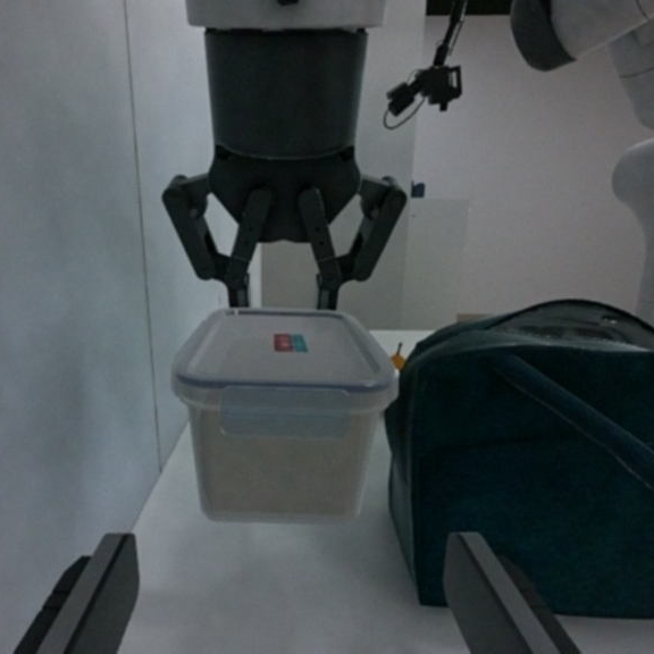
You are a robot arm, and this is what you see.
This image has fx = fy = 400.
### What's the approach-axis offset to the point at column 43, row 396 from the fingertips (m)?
approx. 0.11 meters

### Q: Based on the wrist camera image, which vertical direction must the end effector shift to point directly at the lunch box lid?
up

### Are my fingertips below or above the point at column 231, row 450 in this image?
below

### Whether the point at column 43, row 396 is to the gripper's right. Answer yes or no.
no

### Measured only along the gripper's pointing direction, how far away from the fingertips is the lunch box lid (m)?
approx. 0.03 meters

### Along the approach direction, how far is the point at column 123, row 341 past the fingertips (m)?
approx. 0.22 meters

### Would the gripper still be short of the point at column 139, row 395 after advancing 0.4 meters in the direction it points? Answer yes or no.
no

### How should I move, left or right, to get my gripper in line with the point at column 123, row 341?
left

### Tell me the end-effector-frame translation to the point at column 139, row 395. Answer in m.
0.13 meters to the left / 0.06 meters down / 0.24 meters forward

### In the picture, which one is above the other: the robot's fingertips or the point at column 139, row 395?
the point at column 139, row 395

